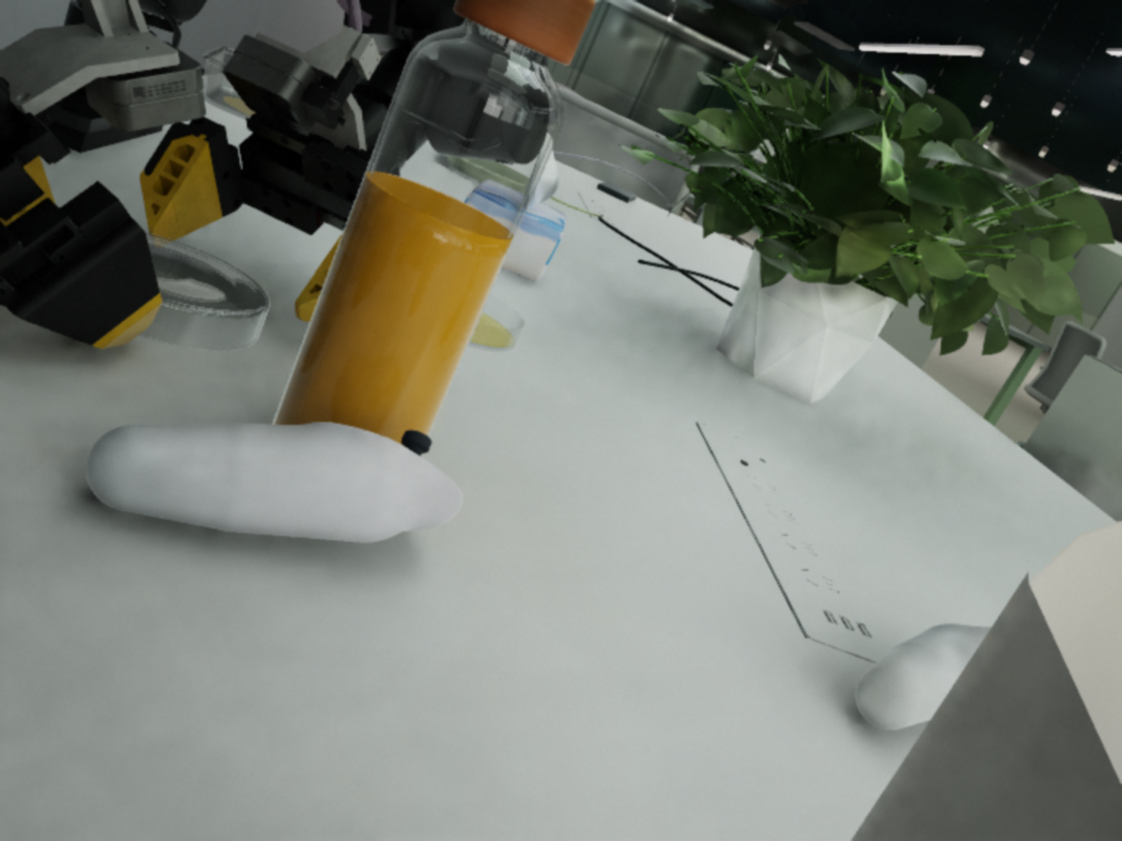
Would you say the white hand controller near (398, 484) is wider than 2.6 cm?
(A) Yes (B) No
A
Looking at this picture, how long is the white hand controller near (398, 484)?
(A) 26.4 cm (B) 12.7 cm
B
Not the pixel distance, the real one: how far is the green potted plant near (823, 219) from the white hand controller near (398, 484)?
(A) 28.0 cm (B) 115.7 cm (C) 56.9 cm
C
